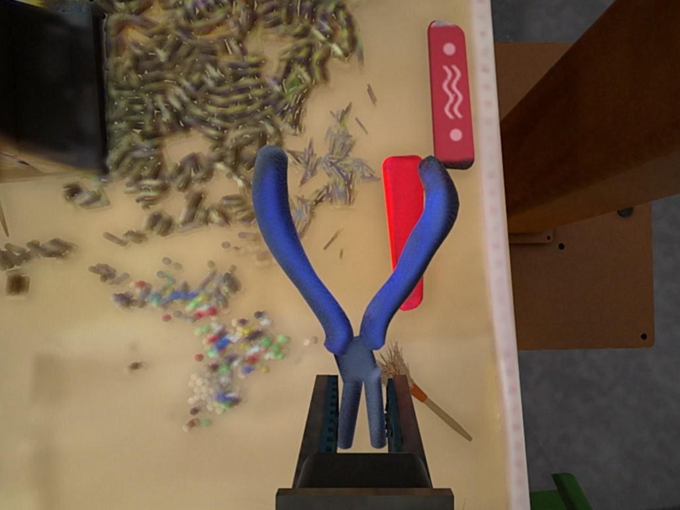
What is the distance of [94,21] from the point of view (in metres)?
0.21

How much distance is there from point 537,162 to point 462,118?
251 millimetres

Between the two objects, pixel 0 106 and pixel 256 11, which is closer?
pixel 0 106

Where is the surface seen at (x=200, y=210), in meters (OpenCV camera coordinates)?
(-0.074, -0.023, 0.201)

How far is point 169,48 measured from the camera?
207 mm

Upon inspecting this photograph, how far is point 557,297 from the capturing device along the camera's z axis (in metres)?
0.63

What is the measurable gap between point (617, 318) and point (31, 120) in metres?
0.81

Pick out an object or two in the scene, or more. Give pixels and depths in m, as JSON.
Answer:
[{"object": "blue pliers", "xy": [361, 365], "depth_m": 0.144}, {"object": "flat red bar", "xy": [451, 118], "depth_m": 0.195}, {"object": "bristly stick", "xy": [387, 372], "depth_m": 0.184}]

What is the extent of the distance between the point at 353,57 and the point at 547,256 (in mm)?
577

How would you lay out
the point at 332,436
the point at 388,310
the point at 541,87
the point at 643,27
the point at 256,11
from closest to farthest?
the point at 332,436 → the point at 388,310 → the point at 256,11 → the point at 643,27 → the point at 541,87

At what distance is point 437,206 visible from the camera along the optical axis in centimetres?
14.4

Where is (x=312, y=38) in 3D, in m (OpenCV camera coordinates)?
(-0.014, -0.118, 0.208)

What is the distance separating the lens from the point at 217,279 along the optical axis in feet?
0.65

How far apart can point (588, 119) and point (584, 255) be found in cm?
41.6

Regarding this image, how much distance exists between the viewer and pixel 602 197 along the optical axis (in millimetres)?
369

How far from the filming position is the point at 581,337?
2.044 ft

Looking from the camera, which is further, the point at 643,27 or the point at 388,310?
the point at 643,27

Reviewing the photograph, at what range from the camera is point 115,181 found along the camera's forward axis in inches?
7.95
